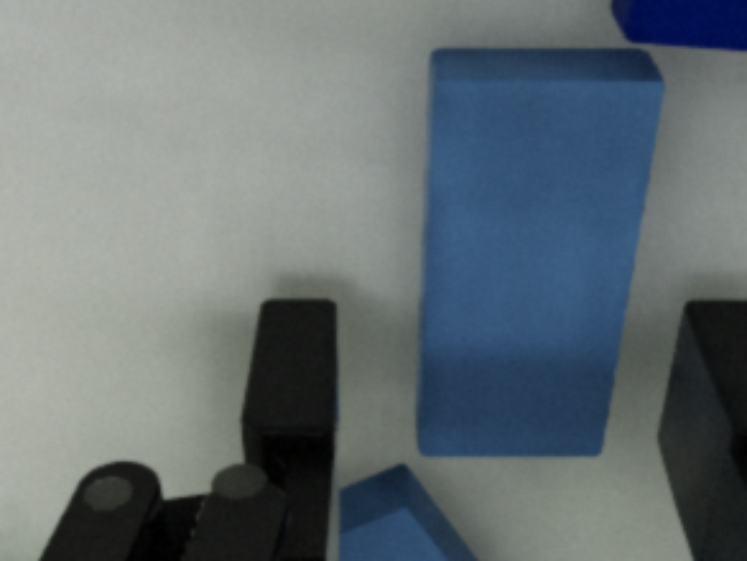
The width across the light blue domino at (562, 177) works out to 2.0 cm.
As far as I can tell, the light blue domino at (562, 177) is 9.6 cm from the camera.
